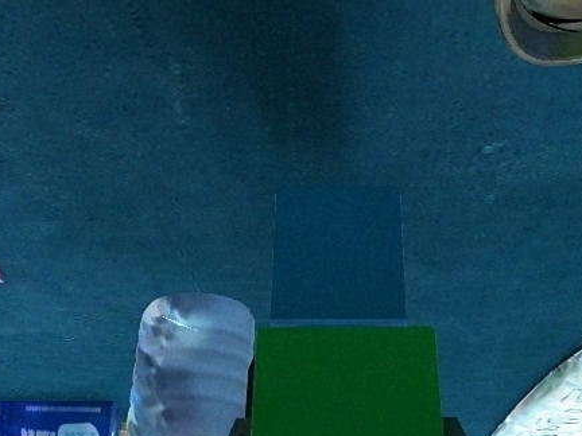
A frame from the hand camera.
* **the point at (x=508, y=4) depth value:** 10.4 cm.
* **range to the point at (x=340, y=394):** 12.2 cm.
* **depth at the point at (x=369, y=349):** 12.5 cm.
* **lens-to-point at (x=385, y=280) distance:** 17.0 cm.
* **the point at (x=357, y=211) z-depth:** 17.9 cm.
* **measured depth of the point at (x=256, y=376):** 12.4 cm.
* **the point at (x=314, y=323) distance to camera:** 16.6 cm.
